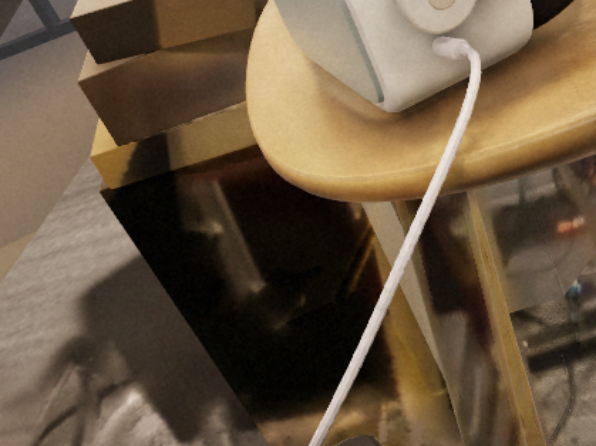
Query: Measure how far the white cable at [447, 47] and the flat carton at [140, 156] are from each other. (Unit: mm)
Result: 554
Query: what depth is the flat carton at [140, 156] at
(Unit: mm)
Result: 874
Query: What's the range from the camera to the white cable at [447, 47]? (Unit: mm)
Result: 364
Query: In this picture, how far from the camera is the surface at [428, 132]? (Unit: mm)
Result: 364
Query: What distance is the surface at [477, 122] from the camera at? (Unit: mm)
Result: 346
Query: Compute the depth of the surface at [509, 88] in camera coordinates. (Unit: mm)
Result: 365
